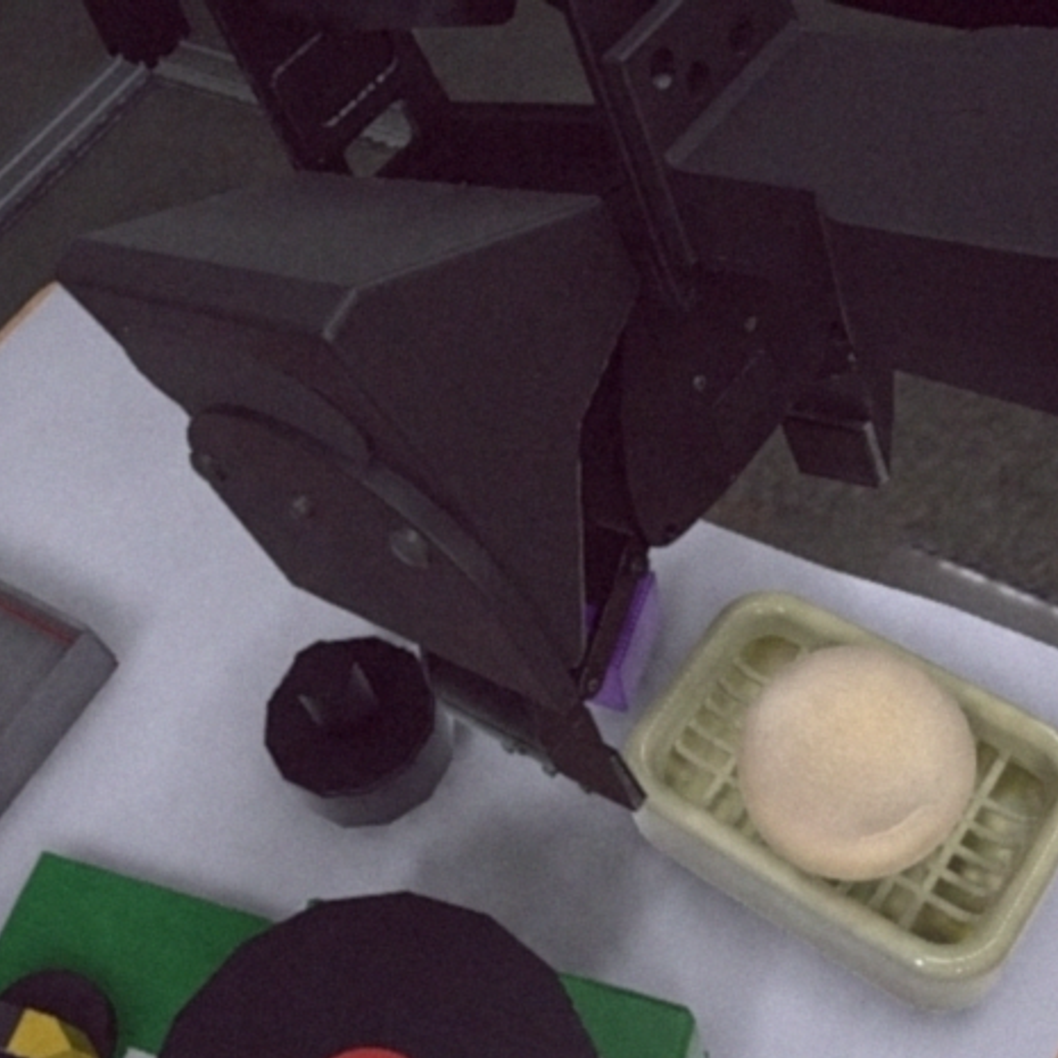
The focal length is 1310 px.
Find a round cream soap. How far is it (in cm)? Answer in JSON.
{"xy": [868, 751], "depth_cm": 36.1}
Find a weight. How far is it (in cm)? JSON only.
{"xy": [342, 729], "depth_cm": 41.5}
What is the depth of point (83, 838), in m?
0.454
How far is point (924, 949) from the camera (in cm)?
35.5
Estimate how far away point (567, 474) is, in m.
0.220
